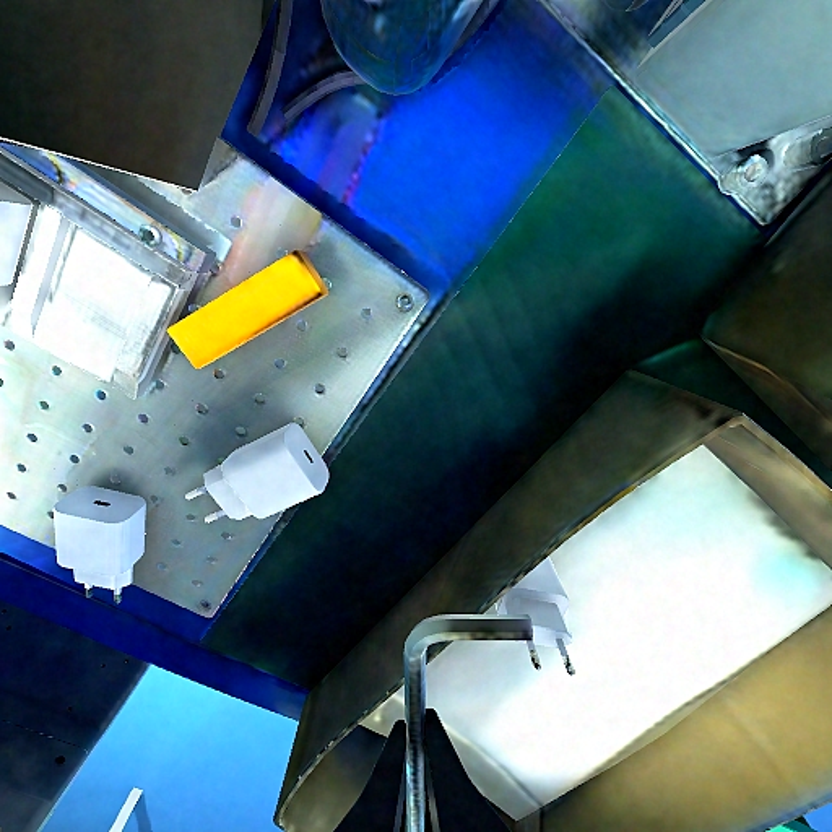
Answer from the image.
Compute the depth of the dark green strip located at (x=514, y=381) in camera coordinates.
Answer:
8.8 inches
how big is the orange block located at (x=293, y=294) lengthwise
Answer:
3.2 inches
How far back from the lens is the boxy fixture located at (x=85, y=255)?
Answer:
7.2 inches
